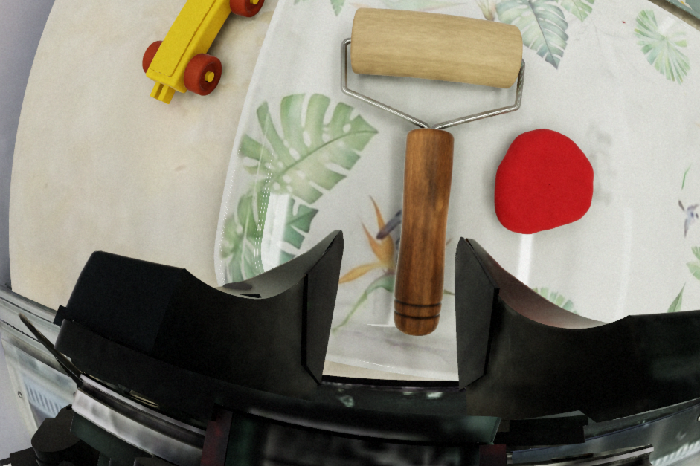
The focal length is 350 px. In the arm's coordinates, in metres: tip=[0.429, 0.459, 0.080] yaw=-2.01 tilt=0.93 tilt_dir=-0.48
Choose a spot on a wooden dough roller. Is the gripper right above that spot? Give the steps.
Wooden dough roller: at (447, 55)
Spot straight below the gripper: (399, 228)
Gap right in the image ≈ 0.017 m
Gap up in the image ≈ 0.096 m
Image right, in the arm's axes = (cos(yaw), sin(yaw)) = (cos(-2.01), sin(-2.01)) = (-0.425, -0.905)
Image up, in the arm's axes = (-sin(yaw), cos(yaw)) = (0.905, -0.425)
Move = gap right × image right + gap up × image up = 0.017 × (-0.425, -0.905) + 0.096 × (0.905, -0.425) = (0.080, -0.056) m
New position = tip + move = (0.429, 0.459) + (0.080, -0.056) = (0.509, 0.403) m
Length of the move = √(0.080² + (-0.056)²) = 0.098 m
Lined up (within 0.02 m)? 0.098 ≥ 0.02, so no
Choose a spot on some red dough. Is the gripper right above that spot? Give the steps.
Red dough: at (539, 160)
Spot straight below the gripper: (399, 228)
Gap right in the image ≈ 0.079 m
Gap up in the image ≈ 0.047 m
Image right, in the arm's axes = (cos(yaw), sin(yaw)) = (cos(-2.01), sin(-2.01)) = (-0.425, -0.905)
Image up, in the arm's axes = (-sin(yaw), cos(yaw)) = (0.905, -0.425)
Move = gap right × image right + gap up × image up = 0.079 × (-0.425, -0.905) + 0.047 × (0.905, -0.425) = (0.009, -0.091) m
New position = tip + move = (0.429, 0.459) + (0.009, -0.091) = (0.438, 0.368) m
Length of the move = √(0.009² + (-0.091)²) = 0.091 m
Lined up (within 0.02 m)? 0.091 ≥ 0.02, so no
